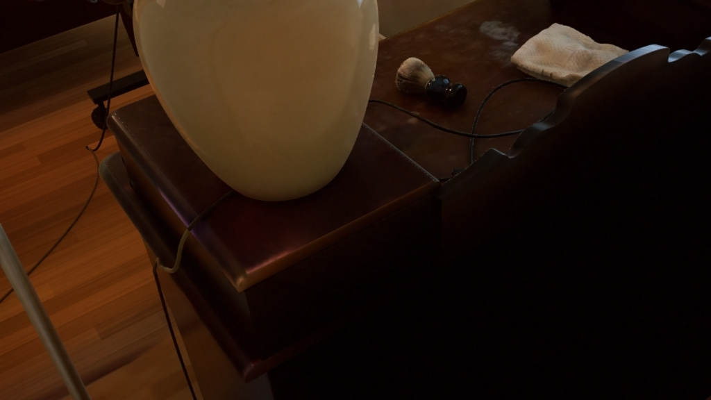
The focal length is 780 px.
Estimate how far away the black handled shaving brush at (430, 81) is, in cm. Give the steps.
Actual span: about 10.8 cm
Edges: (398, 70), (466, 94)
Apparent span = sqrt((466 - 398)^2 + (94 - 70)^2) = 72 px
Depth = focal length * actual span / apparent span = 780 * 10.8 / 72 = 117.0 cm
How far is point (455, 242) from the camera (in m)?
0.882
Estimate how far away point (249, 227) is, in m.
0.785
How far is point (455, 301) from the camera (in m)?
0.974
